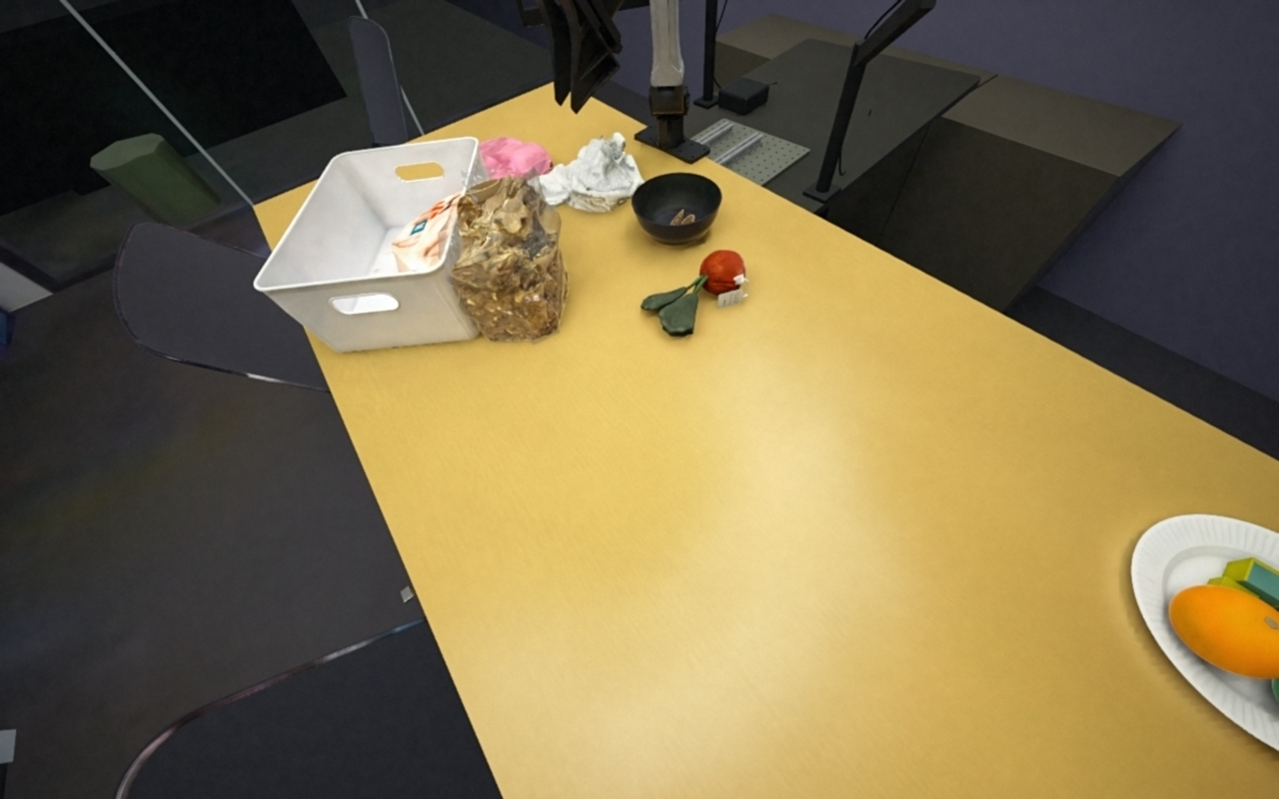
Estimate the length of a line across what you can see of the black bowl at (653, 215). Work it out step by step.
Physical span ≈ 16.5 cm
Opposite edges: (632, 208), (719, 208)
Span in the image = 719 - 632 = 87 px
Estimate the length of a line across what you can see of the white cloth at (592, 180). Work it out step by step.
Physical span ≈ 13.9 cm
Opposite edges: (577, 157), (612, 210)
Span in the image = √((612 - 577)² + (210 - 157)²) = 64 px
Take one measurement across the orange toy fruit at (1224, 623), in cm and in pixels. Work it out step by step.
Physical span ≈ 7.5 cm
Opposite edges: (1224, 586), (1224, 670)
Span in the image = 670 - 586 = 84 px
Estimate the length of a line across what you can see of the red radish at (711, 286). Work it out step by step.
Physical span ≈ 17.1 cm
Opposite edges: (660, 322), (744, 264)
Span in the image = √((744 - 660)² + (322 - 264)²) = 102 px
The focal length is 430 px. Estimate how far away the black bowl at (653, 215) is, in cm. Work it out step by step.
Distance from the camera = focal length × physical span / span in the image = 430 × 16.5 / 87 = 81.6 cm
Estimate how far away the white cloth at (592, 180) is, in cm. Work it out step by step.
Distance from the camera = focal length × physical span / span in the image = 430 × 13.9 / 64 = 93.4 cm
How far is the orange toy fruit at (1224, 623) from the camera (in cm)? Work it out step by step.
Distance from the camera = focal length × physical span / span in the image = 430 × 7.5 / 84 = 38.4 cm
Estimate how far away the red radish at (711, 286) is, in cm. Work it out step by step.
Distance from the camera = focal length × physical span / span in the image = 430 × 17.1 / 102 = 72.1 cm
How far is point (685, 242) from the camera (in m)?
0.808
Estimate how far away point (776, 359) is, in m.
0.663
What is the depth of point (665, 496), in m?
0.558
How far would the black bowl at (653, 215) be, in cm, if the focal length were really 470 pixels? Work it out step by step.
Distance from the camera = focal length × physical span / span in the image = 470 × 16.5 / 87 = 89.1 cm
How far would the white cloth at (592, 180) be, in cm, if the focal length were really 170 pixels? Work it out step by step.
Distance from the camera = focal length × physical span / span in the image = 170 × 13.9 / 64 = 36.9 cm
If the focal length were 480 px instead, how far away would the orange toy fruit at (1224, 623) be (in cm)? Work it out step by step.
Distance from the camera = focal length × physical span / span in the image = 480 × 7.5 / 84 = 42.9 cm
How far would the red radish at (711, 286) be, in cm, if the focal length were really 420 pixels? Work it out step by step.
Distance from the camera = focal length × physical span / span in the image = 420 × 17.1 / 102 = 70.4 cm
